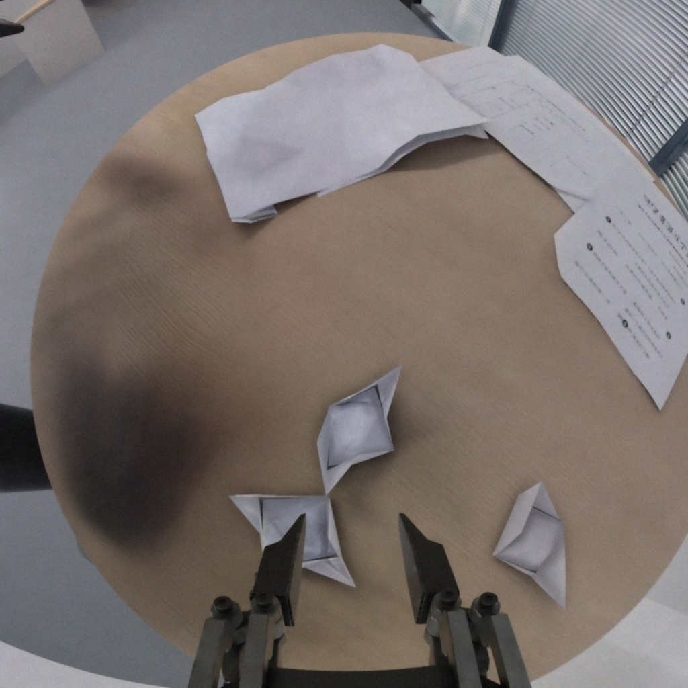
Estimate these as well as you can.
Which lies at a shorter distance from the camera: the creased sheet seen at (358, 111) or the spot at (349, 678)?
The spot at (349, 678)
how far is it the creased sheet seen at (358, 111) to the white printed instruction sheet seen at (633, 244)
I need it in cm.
34.5cm
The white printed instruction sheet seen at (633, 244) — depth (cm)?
29.3cm
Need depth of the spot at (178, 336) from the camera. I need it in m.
0.269m
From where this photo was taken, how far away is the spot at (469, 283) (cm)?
27.9cm
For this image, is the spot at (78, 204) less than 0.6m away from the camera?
Yes
